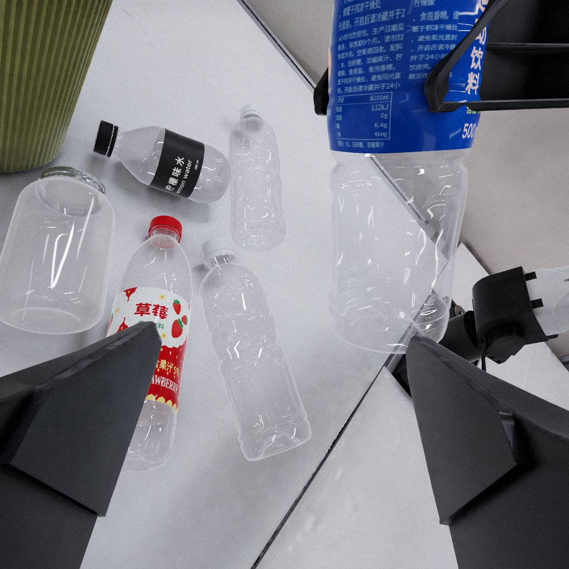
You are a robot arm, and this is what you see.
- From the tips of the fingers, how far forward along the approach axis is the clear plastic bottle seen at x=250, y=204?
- approximately 26.5 cm
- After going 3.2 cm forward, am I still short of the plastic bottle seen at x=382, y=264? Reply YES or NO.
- YES
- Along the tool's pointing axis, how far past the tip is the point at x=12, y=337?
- approximately 7.7 cm
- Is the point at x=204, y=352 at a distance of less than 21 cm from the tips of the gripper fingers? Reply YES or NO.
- NO
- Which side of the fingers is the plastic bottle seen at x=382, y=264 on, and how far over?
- 4.3 cm right
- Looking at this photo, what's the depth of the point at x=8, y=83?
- approximately 28.5 cm
